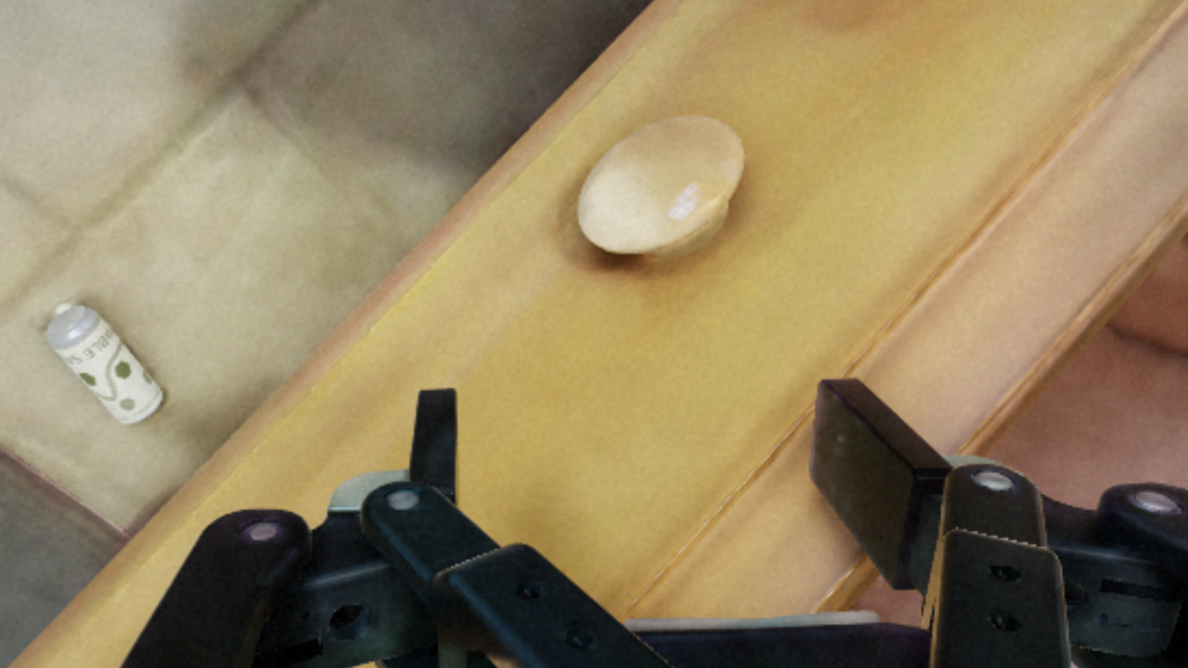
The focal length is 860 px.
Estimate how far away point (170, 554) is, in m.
0.266
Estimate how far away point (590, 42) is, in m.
0.758
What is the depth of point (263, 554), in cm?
10.7
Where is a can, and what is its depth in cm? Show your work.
Location: (100, 356)
Opposite edges: (60, 314), (149, 414)
Size in the image = √((149 - 60)² + (414 - 314)²) = 134 px
Real size ≈ 9.6 cm
Distance = focal length · real size / size in the image = 860 · 9.6 / 134 = 61.6 cm
